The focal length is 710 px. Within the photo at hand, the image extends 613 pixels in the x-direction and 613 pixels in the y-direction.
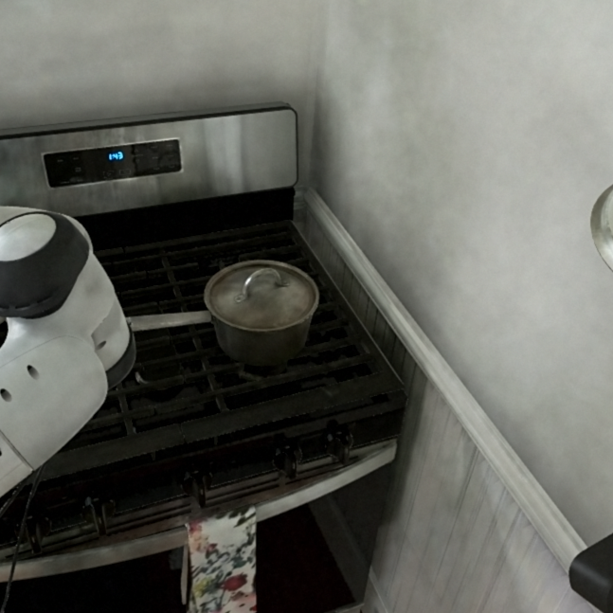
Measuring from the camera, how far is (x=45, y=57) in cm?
133.5

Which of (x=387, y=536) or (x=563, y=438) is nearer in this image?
(x=563, y=438)

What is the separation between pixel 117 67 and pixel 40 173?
268 mm

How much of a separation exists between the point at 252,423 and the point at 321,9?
2.917 feet

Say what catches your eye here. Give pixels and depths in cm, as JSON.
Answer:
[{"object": "stove knob", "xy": [336, 447], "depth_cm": 120.2}, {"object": "steel lid", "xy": [277, 298], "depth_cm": 117.0}, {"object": "floral dish towel", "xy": [220, 549], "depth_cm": 118.2}, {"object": "silver pot", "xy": [244, 343], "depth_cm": 115.2}, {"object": "grate", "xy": [244, 421], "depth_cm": 110.4}]

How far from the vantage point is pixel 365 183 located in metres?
1.435

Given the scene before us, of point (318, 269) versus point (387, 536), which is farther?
point (387, 536)

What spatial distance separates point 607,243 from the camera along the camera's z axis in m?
0.545

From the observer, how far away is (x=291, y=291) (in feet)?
3.915

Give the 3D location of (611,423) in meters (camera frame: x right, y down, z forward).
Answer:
(0.378, 0.144, 0.875)

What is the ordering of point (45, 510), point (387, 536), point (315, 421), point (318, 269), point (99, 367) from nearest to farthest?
point (99, 367)
point (45, 510)
point (315, 421)
point (318, 269)
point (387, 536)

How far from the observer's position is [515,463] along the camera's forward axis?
107.8 cm

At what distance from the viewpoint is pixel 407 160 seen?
1250mm

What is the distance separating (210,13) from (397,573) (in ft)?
4.190

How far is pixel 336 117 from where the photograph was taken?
1513mm

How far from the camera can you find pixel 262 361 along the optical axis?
118.0cm

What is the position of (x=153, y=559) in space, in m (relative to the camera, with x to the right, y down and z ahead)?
(-0.271, 0.446, 1.243)

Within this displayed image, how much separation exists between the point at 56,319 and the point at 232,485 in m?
0.612
